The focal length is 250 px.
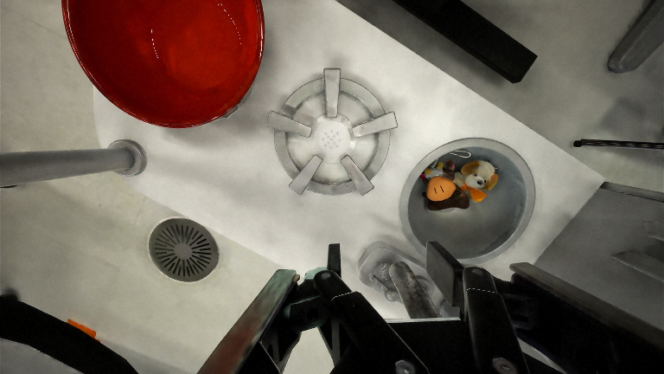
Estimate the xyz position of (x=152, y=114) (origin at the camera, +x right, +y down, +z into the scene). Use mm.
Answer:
(-157, -63, 218)

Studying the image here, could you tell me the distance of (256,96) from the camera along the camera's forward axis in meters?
0.281

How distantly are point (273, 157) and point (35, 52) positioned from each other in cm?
89.9

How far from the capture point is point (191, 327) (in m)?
0.869

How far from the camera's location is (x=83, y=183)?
2.491 feet

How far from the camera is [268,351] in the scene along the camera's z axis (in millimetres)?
90

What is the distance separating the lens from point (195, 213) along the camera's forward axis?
314 mm

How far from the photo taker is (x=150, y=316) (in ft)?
2.828

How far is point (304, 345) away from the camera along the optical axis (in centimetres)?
87.7

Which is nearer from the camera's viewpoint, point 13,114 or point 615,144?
point 615,144

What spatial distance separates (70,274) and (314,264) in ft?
3.301

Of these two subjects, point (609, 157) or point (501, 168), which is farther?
point (609, 157)

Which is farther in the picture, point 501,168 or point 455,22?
point 455,22

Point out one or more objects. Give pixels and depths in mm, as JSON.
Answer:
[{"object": "faucet spout", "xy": [407, 293], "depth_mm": 191}]

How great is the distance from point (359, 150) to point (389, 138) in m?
0.036

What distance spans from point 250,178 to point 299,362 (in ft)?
2.857

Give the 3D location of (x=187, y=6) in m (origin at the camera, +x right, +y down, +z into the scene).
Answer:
(-0.139, -0.172, 0.238)

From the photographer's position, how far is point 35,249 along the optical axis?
0.813 m
